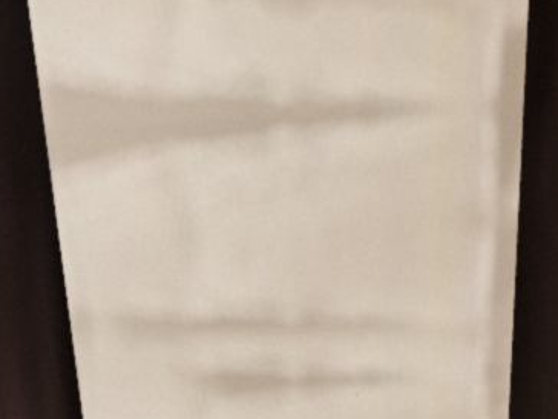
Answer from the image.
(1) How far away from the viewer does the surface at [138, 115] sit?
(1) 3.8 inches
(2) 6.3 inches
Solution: 2
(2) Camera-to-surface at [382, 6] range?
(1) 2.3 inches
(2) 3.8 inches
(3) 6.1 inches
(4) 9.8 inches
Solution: 3
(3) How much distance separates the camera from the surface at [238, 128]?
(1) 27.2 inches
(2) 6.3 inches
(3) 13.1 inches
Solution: 2
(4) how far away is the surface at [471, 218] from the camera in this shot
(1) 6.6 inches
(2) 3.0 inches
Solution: 1
